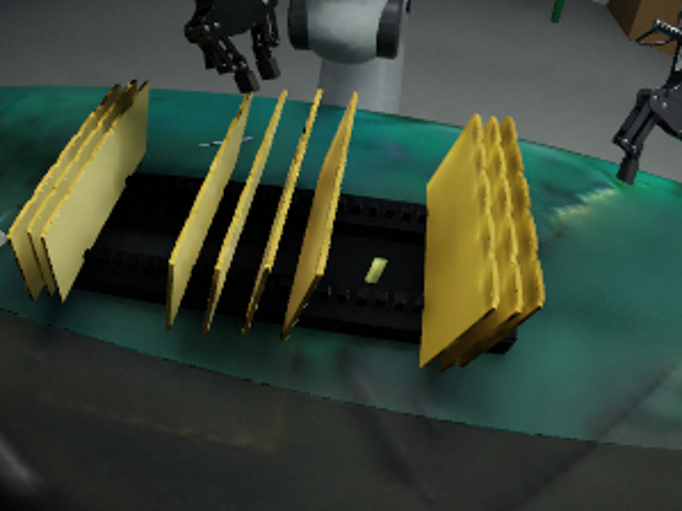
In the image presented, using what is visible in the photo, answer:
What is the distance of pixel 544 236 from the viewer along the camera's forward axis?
1.692 ft

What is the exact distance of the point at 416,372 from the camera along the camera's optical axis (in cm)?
40.9

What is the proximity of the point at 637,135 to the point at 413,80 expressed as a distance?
1877 mm

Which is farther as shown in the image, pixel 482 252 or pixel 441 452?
pixel 441 452

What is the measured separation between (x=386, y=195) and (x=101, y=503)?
42.0cm

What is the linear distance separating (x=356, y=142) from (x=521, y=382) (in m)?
0.35

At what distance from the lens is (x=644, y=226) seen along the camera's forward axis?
1.763 ft

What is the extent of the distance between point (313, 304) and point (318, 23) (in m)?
0.39

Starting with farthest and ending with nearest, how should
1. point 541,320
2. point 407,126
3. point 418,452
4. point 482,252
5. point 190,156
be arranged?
point 407,126 > point 190,156 > point 541,320 > point 418,452 > point 482,252

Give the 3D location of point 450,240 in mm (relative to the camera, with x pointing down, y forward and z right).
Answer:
(-13, 408, 93)

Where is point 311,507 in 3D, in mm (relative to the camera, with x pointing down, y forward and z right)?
(191, 334, -20)

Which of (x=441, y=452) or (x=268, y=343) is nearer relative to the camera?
(x=441, y=452)

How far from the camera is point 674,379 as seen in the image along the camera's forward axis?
408mm

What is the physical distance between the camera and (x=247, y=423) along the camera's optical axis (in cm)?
37.4

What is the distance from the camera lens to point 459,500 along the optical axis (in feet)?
1.12

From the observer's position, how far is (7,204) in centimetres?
51.4

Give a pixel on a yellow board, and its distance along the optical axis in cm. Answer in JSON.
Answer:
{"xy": [450, 281], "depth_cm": 38.2}

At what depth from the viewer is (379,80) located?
88.1 cm
